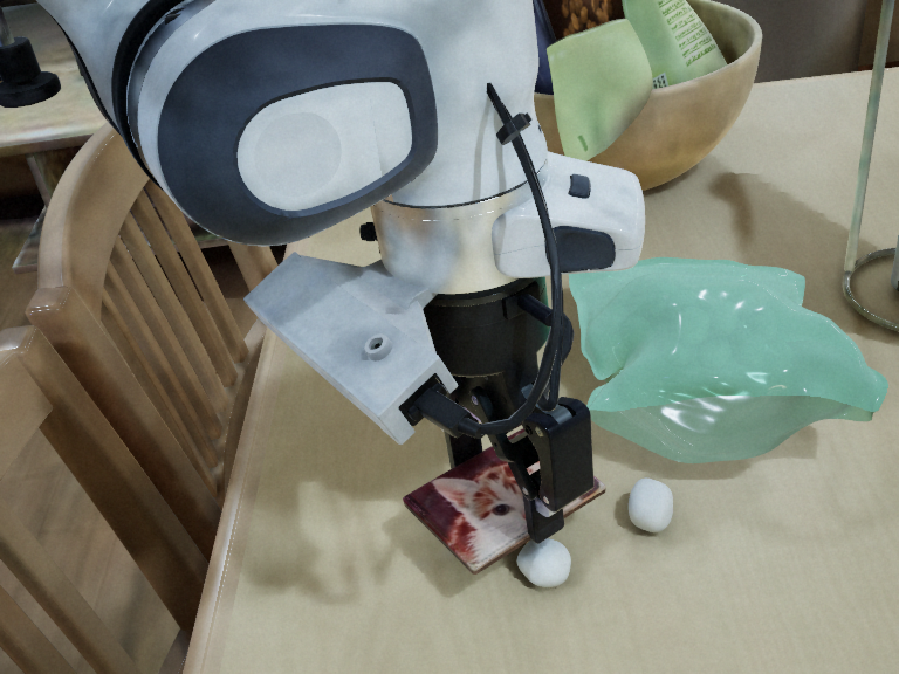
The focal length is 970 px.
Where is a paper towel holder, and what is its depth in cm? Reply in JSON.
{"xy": [879, 56], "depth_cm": 68.6}
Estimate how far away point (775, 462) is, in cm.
63.2
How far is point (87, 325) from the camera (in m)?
0.735
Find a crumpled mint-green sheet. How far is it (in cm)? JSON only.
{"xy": [671, 324], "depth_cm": 61.0}
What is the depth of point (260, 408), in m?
0.741
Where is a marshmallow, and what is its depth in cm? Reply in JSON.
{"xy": [654, 504], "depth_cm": 58.2}
